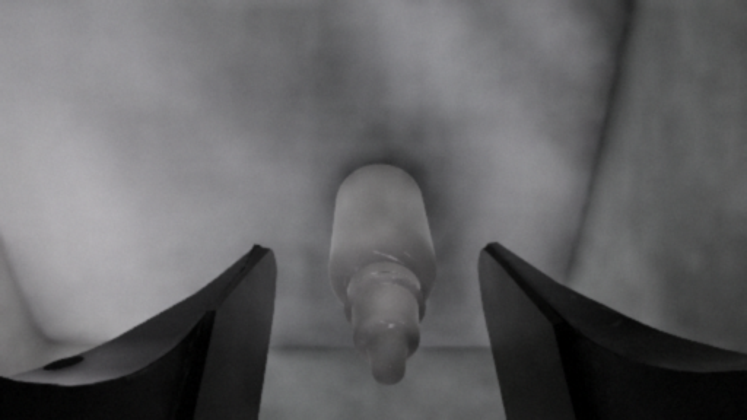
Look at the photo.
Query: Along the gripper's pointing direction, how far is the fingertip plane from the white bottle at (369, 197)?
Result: 14 mm
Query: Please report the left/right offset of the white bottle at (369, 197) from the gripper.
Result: left by 1 mm
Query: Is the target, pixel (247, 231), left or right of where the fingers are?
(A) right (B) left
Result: B
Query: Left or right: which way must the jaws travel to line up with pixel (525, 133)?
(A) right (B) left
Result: A
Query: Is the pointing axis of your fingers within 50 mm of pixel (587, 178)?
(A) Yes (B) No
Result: B
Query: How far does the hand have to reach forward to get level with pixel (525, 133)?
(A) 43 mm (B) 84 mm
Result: A
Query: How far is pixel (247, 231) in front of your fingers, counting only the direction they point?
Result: 28 mm
